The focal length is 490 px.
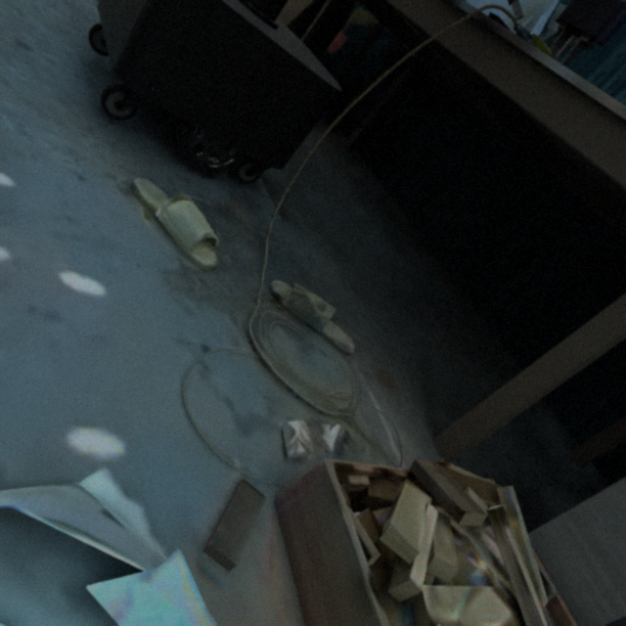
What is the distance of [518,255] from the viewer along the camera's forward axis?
2423mm

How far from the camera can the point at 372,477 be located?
767 millimetres

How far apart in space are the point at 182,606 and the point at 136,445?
0.763 ft

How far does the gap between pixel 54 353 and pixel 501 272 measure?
2.223 metres

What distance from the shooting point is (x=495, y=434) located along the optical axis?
4.990 ft

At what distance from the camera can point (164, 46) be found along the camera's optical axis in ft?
3.698

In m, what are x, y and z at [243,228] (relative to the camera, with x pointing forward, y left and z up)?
(1.358, 0.192, 0.232)

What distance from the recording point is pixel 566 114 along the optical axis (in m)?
1.004

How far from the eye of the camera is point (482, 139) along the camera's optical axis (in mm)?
2737

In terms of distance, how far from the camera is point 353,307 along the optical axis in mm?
1479

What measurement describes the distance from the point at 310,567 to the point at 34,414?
40.6 centimetres

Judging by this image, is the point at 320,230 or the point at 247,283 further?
the point at 320,230

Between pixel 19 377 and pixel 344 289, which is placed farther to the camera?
pixel 344 289

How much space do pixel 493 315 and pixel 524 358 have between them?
0.267 meters

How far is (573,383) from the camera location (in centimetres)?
209.9

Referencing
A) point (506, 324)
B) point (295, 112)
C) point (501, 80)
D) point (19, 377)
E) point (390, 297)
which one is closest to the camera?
point (19, 377)

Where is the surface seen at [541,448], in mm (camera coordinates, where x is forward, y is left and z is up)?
(1709, -790, -468)
